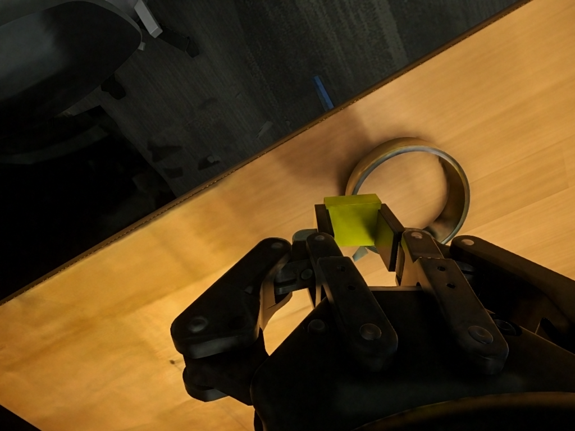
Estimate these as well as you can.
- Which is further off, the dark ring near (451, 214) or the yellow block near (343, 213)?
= dark ring
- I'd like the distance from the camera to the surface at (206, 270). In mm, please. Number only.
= 261
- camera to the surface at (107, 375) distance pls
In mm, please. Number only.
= 323
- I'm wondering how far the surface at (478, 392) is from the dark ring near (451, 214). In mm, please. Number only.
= 181
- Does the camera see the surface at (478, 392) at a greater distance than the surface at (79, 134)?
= No.
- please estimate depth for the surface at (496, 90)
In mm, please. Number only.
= 197
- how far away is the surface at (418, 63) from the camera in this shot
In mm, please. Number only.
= 197
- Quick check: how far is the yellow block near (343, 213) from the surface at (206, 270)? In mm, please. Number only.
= 154
